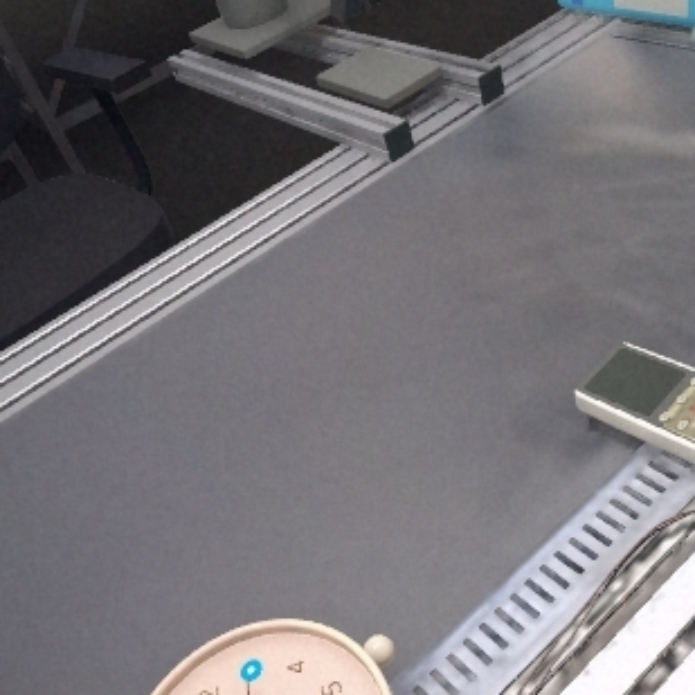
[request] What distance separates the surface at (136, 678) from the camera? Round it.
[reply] about 44 cm
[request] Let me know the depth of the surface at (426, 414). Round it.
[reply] about 52 cm
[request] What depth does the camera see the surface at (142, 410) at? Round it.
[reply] about 60 cm
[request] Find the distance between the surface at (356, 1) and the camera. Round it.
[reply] about 84 cm
